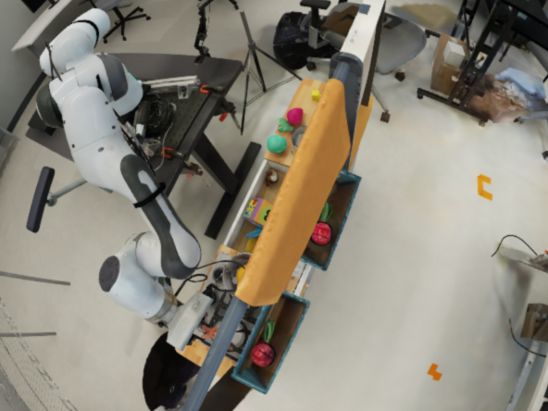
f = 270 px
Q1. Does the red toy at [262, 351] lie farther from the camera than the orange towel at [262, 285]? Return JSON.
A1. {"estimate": true}

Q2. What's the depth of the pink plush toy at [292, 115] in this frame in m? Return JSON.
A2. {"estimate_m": 0.93}

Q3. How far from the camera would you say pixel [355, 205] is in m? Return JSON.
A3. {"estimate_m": 1.42}

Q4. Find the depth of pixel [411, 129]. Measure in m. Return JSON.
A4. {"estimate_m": 1.51}

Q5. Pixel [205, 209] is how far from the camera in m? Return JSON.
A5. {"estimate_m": 1.55}

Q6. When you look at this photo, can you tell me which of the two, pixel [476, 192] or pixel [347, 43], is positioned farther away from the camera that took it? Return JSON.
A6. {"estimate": "pixel [476, 192]"}

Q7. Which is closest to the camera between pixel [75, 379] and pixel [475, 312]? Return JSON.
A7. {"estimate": "pixel [475, 312]"}

